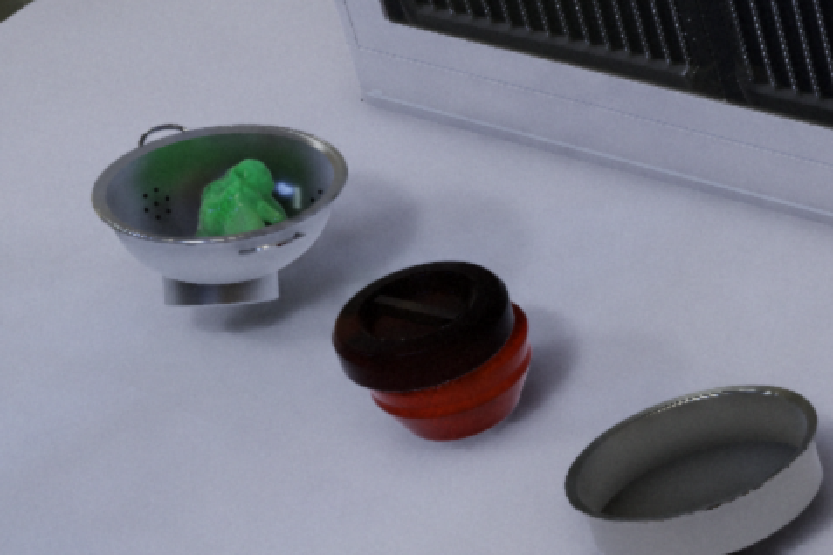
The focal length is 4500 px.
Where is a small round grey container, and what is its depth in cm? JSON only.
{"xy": [760, 477], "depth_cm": 159.8}
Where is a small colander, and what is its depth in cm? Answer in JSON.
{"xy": [247, 273], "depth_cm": 175.4}
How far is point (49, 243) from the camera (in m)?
1.904
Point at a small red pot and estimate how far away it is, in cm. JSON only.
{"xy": [470, 405], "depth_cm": 166.6}
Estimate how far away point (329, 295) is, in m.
1.805
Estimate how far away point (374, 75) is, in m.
1.923
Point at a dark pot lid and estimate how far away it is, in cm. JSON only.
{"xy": [426, 341], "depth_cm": 165.6}
